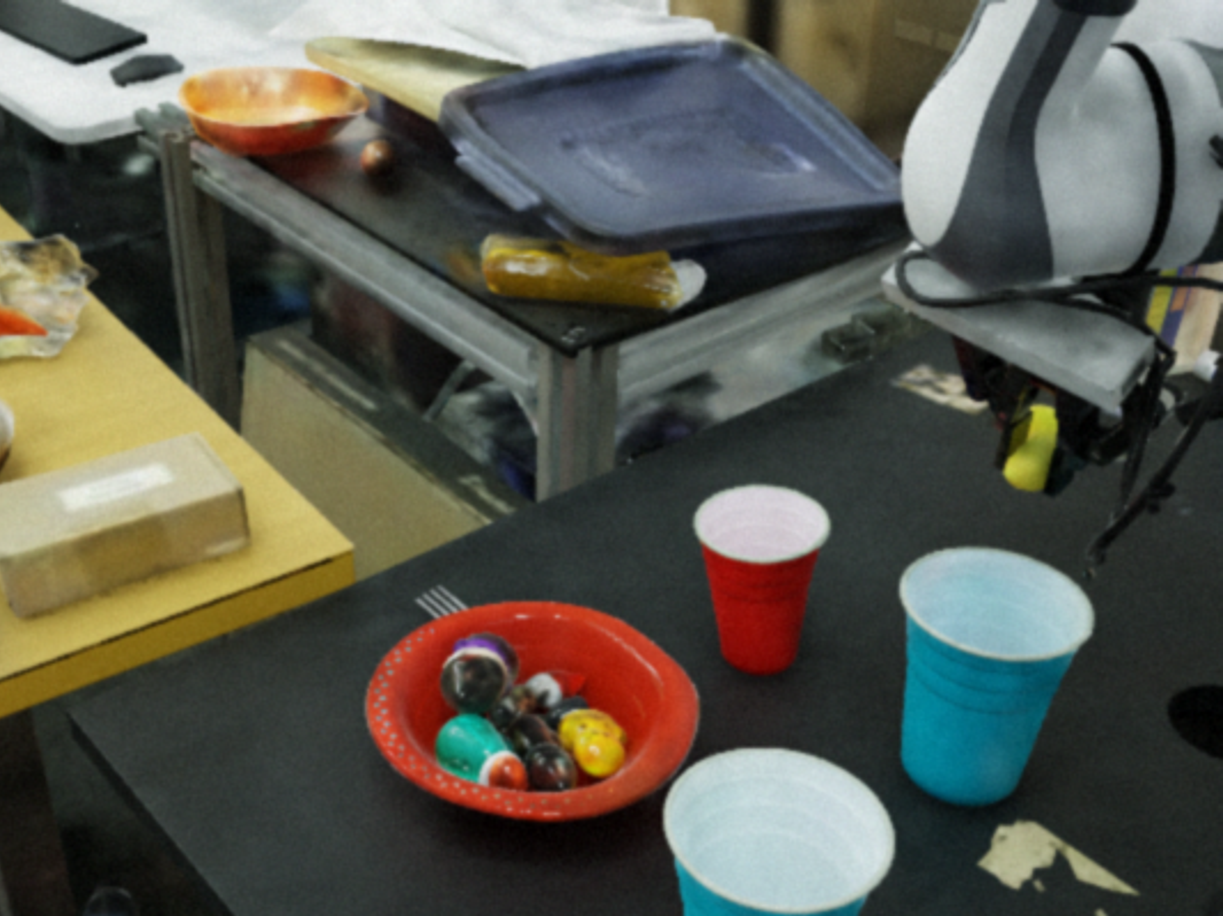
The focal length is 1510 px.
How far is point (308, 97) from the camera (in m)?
1.531
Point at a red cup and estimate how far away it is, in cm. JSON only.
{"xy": [767, 609], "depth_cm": 87.7}
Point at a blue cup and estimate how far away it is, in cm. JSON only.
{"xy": [1003, 678], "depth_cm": 75.3}
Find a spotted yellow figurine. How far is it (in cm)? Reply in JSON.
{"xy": [604, 742], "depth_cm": 80.3}
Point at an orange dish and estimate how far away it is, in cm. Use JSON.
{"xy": [290, 92], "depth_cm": 153.7}
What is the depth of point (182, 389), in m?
1.176
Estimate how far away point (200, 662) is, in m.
0.929
